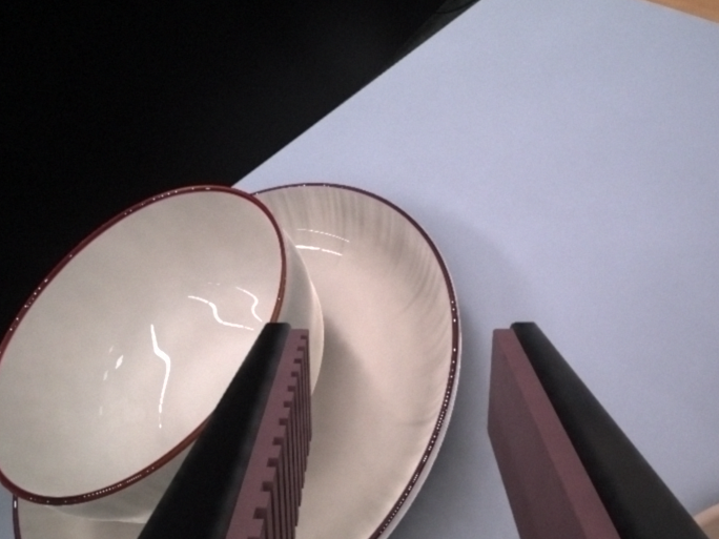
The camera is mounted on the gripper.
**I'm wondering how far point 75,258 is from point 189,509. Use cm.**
21.0 centimetres

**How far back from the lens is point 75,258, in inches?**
9.8 inches

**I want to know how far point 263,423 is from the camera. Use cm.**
7.7 centimetres

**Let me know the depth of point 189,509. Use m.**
0.062 metres

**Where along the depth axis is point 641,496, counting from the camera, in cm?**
6.2 centimetres

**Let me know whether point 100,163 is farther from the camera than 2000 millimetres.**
no

